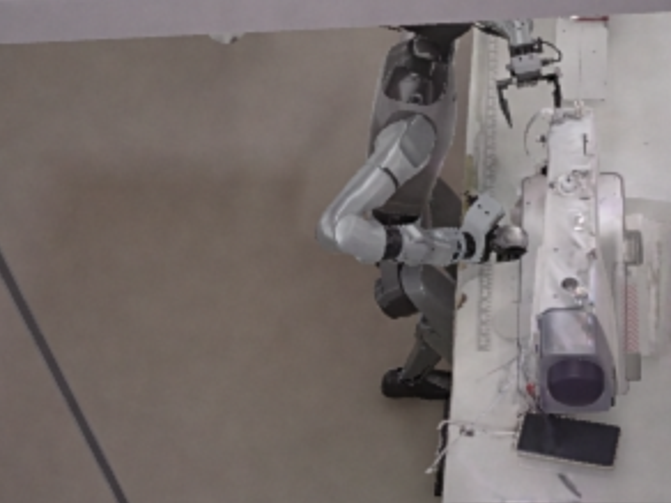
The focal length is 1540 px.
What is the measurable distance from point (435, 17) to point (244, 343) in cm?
278.8

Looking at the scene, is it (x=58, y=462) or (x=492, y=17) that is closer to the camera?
(x=492, y=17)

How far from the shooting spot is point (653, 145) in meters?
2.809

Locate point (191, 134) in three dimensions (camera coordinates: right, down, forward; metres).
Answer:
(-0.389, -0.317, 4.162)

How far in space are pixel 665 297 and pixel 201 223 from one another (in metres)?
1.634

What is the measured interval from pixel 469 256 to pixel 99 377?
54.11 inches

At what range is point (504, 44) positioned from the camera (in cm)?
304.3

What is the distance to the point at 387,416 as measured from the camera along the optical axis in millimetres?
3482

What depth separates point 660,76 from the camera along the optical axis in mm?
2916

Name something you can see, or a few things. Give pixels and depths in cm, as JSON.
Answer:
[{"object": "white sewing machine", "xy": [561, 253], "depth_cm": 240.8}, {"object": "sewing machine handwheel", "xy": [566, 387], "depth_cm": 229.3}, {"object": "phone", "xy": [596, 451], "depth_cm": 241.2}]

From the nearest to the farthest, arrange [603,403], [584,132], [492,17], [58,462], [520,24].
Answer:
[492,17]
[603,403]
[584,132]
[520,24]
[58,462]

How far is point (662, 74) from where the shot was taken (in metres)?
2.919

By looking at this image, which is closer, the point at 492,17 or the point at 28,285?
the point at 492,17

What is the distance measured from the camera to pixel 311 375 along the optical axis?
3.589 metres

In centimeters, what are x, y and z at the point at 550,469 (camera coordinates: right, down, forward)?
(33.5, 33.9, 242.0)

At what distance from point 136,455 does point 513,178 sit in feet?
3.974

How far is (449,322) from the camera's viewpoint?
285.4cm

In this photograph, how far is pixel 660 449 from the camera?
2410 millimetres
